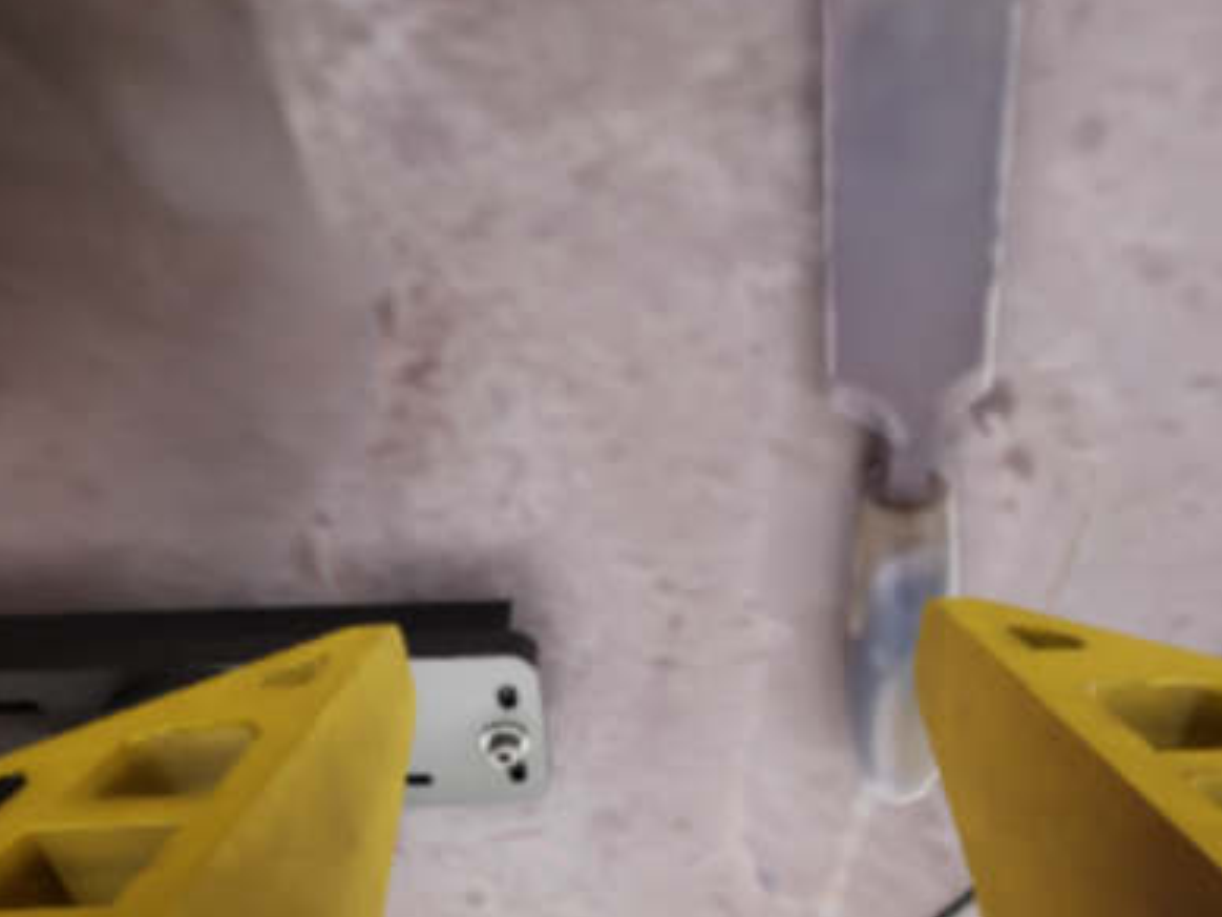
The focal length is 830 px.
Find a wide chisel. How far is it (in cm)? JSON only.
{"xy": [952, 48], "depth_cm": 17.5}
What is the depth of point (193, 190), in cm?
19.7
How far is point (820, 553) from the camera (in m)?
0.258
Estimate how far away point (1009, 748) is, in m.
0.074
